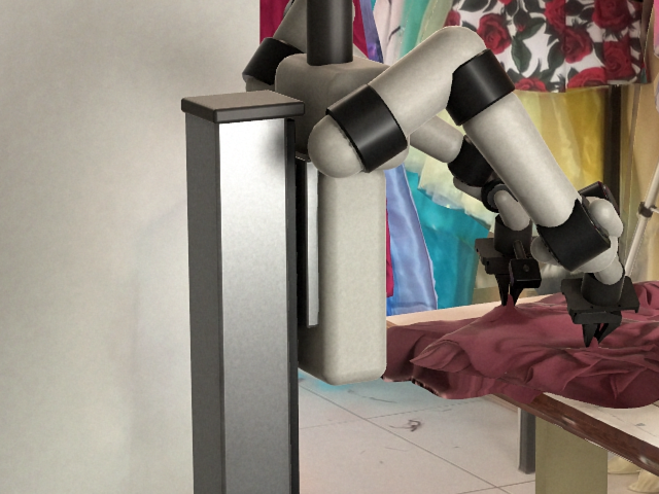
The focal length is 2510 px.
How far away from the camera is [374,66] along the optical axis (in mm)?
3186

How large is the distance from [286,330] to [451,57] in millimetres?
422

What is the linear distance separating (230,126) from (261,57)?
239 mm

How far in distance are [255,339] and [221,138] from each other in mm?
268

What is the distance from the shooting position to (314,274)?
126.71 inches

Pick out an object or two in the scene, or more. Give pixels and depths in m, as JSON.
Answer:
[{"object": "tripod", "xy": [649, 206], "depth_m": 5.321}]

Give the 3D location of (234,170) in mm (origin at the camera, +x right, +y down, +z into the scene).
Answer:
(-119, -96, 3148)

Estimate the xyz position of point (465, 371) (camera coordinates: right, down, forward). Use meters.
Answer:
(0.196, 0.178, 3.611)

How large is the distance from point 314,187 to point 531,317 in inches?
27.32

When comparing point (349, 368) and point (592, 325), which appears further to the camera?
point (592, 325)

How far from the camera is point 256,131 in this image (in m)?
3.151

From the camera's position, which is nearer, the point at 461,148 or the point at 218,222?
the point at 218,222

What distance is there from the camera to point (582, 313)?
11.565ft

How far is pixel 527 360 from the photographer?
356.9cm

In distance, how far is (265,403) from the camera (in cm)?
323.4

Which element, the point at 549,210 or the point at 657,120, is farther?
the point at 657,120

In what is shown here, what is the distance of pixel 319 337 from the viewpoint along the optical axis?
3.237 metres

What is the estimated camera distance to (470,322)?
12.802 ft
